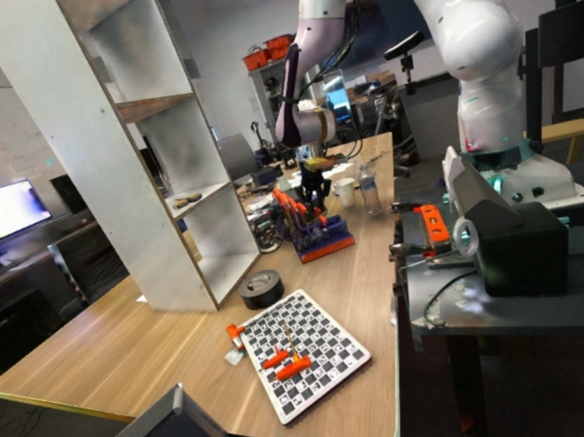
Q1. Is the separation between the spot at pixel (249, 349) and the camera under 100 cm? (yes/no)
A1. Yes

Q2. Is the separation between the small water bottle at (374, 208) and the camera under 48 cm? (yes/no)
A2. No

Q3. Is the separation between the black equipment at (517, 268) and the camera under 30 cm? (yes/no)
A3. No

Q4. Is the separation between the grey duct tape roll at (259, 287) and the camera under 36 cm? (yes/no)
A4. No

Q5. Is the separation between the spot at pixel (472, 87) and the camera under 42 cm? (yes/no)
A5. No

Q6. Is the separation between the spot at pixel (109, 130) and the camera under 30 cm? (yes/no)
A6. No

